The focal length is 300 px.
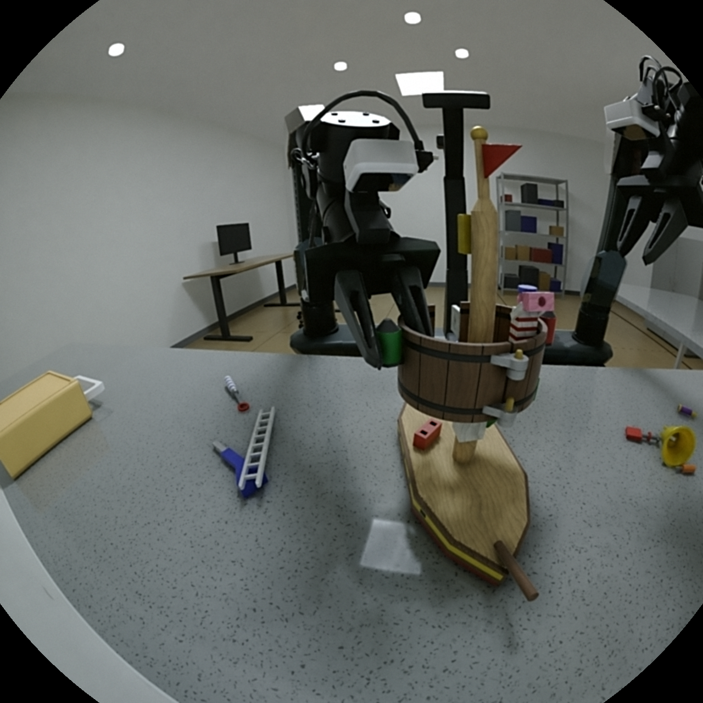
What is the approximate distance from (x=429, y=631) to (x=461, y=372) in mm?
184

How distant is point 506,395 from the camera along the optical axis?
0.586 feet

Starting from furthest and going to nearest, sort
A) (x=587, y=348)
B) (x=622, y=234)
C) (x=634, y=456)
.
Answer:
(x=587, y=348) > (x=634, y=456) > (x=622, y=234)

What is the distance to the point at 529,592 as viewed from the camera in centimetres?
11.3

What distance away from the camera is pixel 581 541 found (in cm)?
16.8

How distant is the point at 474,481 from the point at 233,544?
22.4 centimetres

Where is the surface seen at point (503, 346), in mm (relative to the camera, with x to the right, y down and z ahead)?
(91, -3, 163)

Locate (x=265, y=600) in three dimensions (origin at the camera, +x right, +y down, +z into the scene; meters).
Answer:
(-0.065, 0.189, 0.164)

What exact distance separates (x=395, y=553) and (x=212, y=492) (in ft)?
0.645

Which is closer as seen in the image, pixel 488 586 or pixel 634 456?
pixel 488 586

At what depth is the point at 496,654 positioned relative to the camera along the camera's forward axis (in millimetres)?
106

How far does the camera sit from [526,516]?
18.8 cm

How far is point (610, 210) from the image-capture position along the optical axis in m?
0.351

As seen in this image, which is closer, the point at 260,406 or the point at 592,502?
the point at 592,502

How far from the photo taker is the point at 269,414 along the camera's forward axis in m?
0.393

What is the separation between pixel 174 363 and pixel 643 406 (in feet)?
3.010

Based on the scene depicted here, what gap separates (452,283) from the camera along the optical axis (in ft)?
2.106
